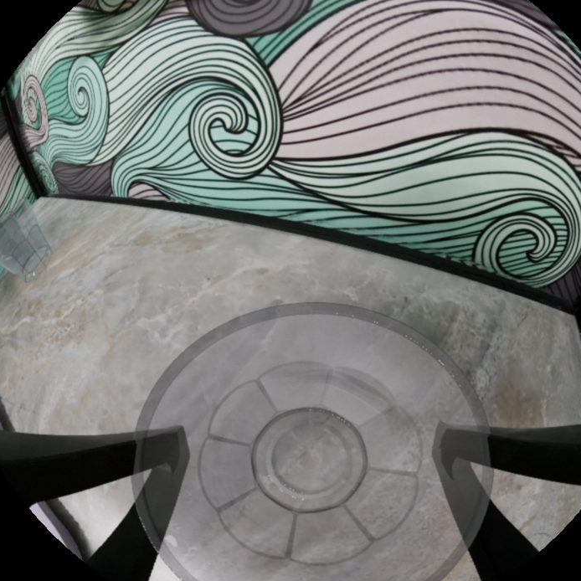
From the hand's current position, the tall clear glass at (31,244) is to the left.
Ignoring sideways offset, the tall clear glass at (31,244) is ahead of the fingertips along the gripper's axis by 10.4 cm.
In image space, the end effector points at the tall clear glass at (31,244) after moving up.
